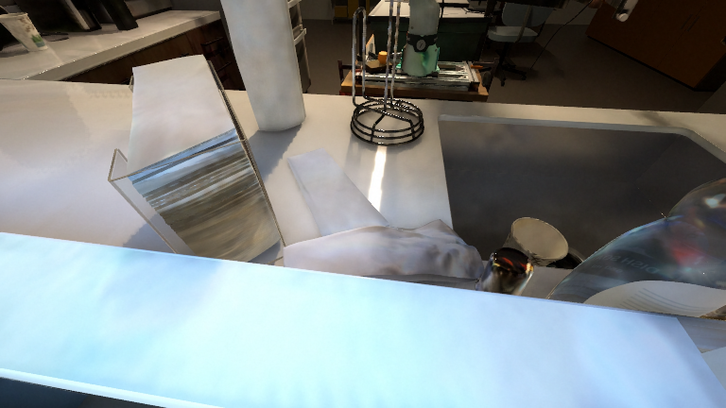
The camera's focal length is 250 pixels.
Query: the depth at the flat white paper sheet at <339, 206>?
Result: 399 millimeters.
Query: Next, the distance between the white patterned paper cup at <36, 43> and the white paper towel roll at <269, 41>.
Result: 1286 millimeters.
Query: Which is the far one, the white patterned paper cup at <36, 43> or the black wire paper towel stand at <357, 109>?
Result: The white patterned paper cup.
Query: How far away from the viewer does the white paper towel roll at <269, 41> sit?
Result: 456 millimeters.
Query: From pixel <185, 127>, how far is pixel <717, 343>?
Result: 420 millimeters.
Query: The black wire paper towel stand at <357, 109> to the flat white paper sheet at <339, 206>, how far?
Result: 281 millimeters.
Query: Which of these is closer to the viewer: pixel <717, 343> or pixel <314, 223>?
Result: Pixel <717, 343>.
